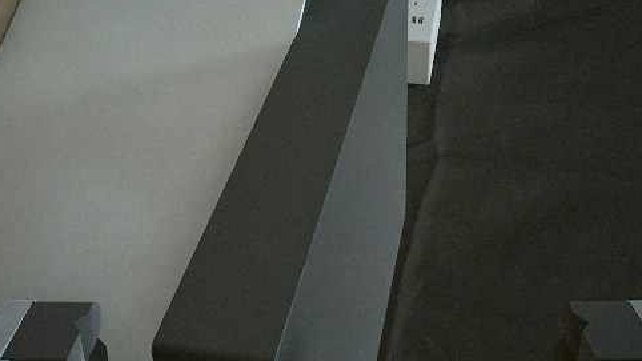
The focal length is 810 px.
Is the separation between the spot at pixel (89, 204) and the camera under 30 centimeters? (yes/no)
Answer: Yes
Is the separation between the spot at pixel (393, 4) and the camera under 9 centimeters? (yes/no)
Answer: No
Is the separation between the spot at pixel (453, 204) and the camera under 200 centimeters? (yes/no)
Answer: Yes
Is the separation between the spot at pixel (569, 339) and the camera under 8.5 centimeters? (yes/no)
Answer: No
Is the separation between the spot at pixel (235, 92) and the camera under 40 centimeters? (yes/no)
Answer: Yes
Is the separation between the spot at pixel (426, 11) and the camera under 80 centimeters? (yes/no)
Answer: No
